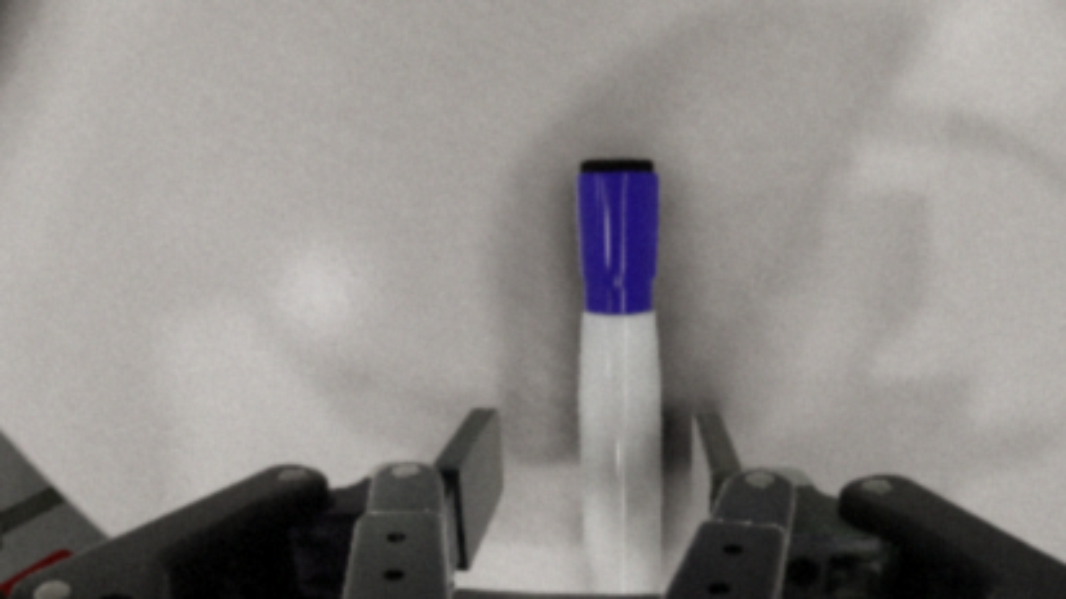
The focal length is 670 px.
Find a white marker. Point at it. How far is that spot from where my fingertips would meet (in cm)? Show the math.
Where the fingertips would meet: pixel (596, 451), depth ≈ 15.1 cm
White marker: pixel (615, 347), depth ≈ 14.0 cm
Ahead = object depth − fingertip depth = 14.0 − 15.1 = -1.1 cm
Right of the fingertips ≈ 0.5 cm
Down from the fingertips ≈ -2.6 cm
Straight-line distance = √(ahead² + right² + down²) = √((-1.1)² + 0.5² + (-2.6)²) = 2.9 cm
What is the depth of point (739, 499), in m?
0.096
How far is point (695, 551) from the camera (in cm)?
7.4
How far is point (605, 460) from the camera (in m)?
0.142
